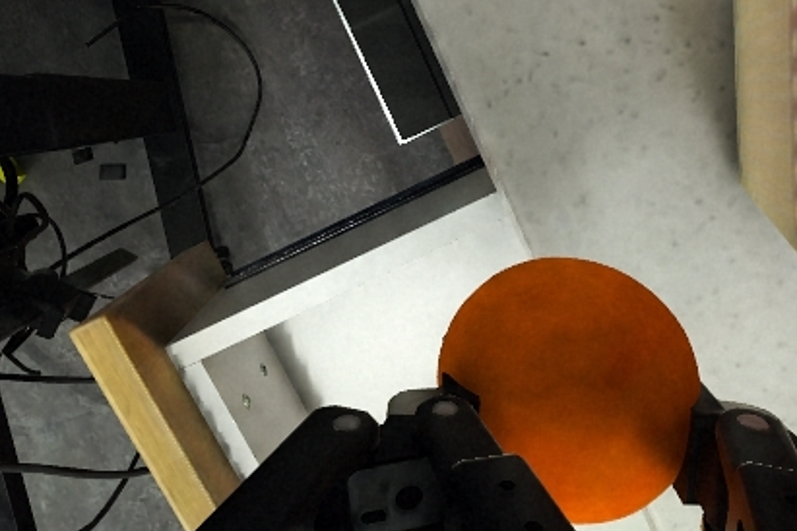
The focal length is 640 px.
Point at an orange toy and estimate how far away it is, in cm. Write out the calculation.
Position in the image: (621, 353)
Opposite edges: (486, 279), (676, 474)
Apparent span = √((676 − 486)² + (474 − 279)²) = 272 px
Actual span ≈ 5.5 cm
Depth = focal length × actual span / apparent span = 640 × 5.5 / 272 = 12.9 cm
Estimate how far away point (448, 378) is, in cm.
14.0
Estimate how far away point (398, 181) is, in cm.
111.0
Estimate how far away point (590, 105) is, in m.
0.226
